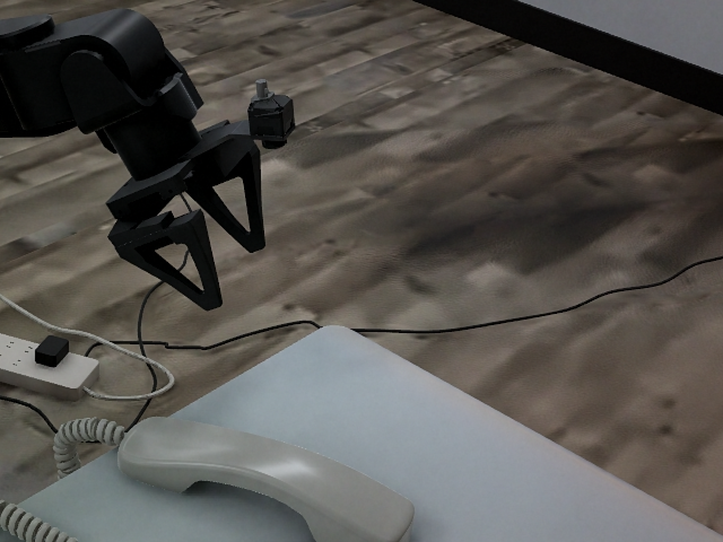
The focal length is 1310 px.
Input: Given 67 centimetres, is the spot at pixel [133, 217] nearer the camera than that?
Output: No.
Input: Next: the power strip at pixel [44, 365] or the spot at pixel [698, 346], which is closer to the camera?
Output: The power strip at pixel [44, 365].
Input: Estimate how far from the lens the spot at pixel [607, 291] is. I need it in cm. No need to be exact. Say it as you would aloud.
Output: Two hundred fifty-seven centimetres.
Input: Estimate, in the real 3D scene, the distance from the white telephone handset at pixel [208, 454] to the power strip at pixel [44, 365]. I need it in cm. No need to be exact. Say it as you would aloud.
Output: One hundred thirty-nine centimetres.
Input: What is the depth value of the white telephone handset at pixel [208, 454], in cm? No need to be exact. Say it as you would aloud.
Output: Eighty-seven centimetres.
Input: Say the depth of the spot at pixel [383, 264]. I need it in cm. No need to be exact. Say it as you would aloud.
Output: Two hundred sixty-five centimetres.
